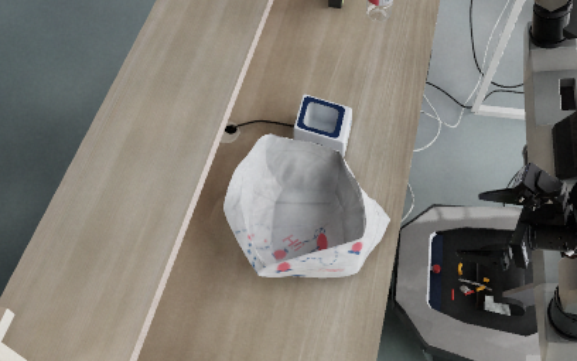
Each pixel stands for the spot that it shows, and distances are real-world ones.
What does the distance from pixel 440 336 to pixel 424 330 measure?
0.044 metres

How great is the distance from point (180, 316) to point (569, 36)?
3.274 feet

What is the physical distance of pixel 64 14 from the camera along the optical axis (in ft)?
8.373

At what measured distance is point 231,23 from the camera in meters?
1.088

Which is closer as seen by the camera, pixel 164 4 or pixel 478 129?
pixel 164 4

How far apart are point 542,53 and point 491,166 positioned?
88.6cm

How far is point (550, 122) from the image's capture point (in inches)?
48.16

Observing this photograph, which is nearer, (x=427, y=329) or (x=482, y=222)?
(x=427, y=329)

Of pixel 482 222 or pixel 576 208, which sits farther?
pixel 482 222

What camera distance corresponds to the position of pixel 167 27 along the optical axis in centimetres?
108.0

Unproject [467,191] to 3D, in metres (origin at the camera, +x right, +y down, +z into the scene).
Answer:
(0.641, 0.040, 2.074)

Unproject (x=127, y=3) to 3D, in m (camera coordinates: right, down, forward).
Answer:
(-0.667, -0.736, 2.591)

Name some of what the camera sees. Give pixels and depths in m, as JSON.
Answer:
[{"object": "white bag", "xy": [266, 198], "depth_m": 1.182}, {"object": "dark pump bottle", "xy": [335, 2], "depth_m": 1.478}]

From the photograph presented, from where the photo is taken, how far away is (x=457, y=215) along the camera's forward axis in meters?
1.737

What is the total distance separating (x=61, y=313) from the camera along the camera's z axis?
2.600 ft

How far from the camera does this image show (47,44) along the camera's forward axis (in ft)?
8.073

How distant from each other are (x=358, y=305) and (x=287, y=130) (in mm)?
422

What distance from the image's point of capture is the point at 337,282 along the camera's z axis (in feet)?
3.597
